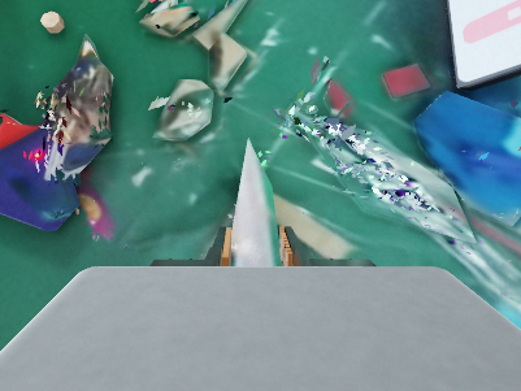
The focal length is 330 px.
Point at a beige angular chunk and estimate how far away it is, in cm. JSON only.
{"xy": [163, 25], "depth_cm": 25.1}
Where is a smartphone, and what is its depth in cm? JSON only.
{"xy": [506, 8], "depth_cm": 22.5}
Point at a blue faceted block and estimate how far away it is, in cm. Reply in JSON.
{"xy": [491, 156], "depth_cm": 22.9}
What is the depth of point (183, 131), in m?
0.230
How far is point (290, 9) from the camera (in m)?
0.266
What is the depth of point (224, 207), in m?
0.224
